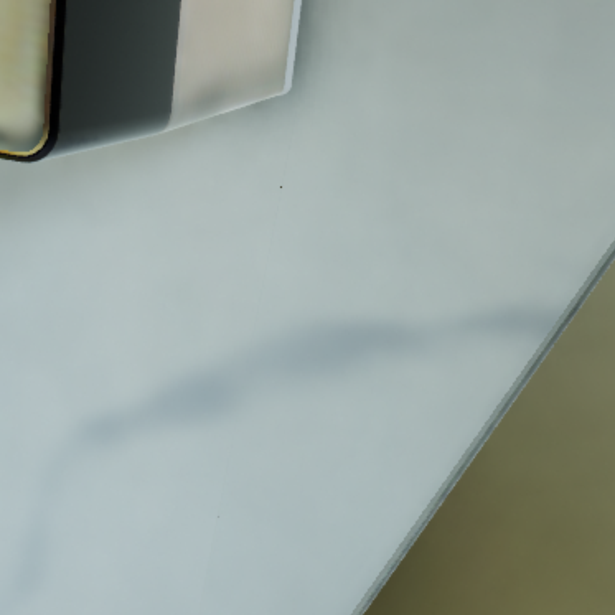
What's the length of the vector from the tapered block seen at (230, 33) to pixel (459, 485), in centimeters?
Answer:
~89.2 centimetres.
Would you say the tapered block seen at (230, 33) lies more than 40 centimetres from where the camera is? Yes or no?
Answer:
No.
In this picture, how far from the camera is pixel (563, 513), in centimeters?
Answer:
~103.7 centimetres.
Tell me the distance between the camera and pixel (594, 503). Measure in centimeters.
Answer:
~102.8 centimetres.
What's farther from the viewpoint: pixel (170, 103) or pixel (66, 14)?
Answer:
Pixel (170, 103).
How far away does pixel (459, 485) sit from the point where this was shot, in centimeters?
Answer:
~105.4 centimetres.
